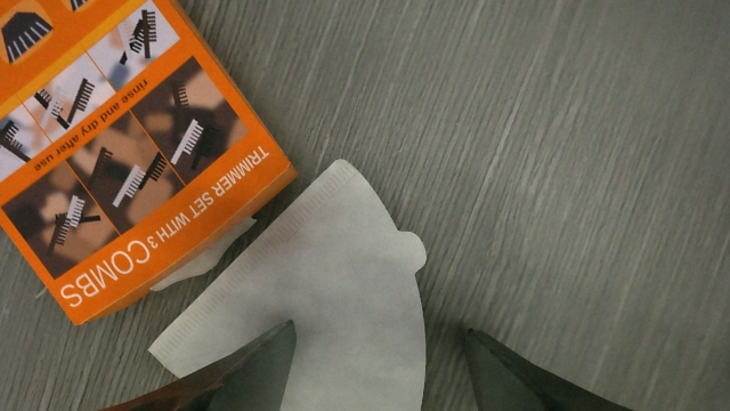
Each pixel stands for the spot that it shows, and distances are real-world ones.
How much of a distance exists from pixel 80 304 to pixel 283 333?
76 mm

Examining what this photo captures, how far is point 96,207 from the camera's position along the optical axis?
0.126 meters

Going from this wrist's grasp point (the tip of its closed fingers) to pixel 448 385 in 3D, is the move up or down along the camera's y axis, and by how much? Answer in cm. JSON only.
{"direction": "down", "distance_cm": 3.0}

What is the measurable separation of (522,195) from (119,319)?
7.17 inches

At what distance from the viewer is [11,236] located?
127 mm

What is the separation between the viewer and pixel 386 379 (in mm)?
144

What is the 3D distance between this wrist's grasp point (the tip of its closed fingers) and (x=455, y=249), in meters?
0.043

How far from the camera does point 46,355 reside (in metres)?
0.153

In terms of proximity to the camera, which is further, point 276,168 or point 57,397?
point 57,397

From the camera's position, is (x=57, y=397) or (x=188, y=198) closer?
(x=188, y=198)

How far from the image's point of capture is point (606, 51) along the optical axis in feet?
0.457

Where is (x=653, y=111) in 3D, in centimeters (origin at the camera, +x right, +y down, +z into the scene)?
(11.6, -3.8, 13.9)

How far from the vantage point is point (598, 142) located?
0.140 meters

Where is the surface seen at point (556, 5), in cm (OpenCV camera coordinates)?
(7.8, -8.1, 14.0)

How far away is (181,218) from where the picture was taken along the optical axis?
125 mm

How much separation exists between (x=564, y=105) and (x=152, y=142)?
0.160 m

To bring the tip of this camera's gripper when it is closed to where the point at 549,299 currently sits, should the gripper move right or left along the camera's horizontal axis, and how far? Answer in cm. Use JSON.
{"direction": "right", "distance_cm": 7.1}

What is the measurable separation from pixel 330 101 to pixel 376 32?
0.034 m

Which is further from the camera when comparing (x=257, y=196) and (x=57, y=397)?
(x=57, y=397)

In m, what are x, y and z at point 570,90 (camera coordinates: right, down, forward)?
(0.084, -0.047, 0.140)

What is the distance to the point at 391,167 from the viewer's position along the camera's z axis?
0.474 ft

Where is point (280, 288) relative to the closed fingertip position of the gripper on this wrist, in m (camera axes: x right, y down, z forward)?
(-0.041, -0.011, 0.009)

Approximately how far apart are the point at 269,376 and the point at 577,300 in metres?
0.124

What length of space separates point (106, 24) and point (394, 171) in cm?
11.8

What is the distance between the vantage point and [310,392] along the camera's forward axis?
0.480 feet
